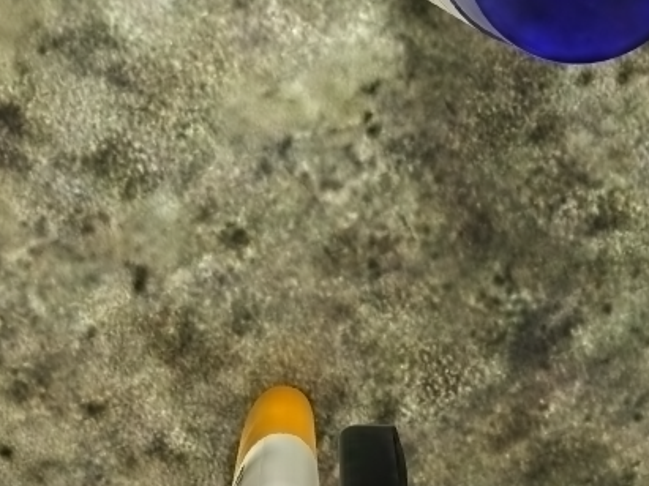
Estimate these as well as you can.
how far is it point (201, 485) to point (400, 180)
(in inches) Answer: 3.8 inches
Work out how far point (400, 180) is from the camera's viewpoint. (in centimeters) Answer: 31.8 centimeters
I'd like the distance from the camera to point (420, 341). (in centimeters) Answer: 32.8 centimeters
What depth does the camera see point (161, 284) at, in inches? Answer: 12.7 inches
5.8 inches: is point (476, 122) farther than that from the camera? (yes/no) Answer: yes
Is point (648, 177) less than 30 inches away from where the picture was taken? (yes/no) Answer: yes
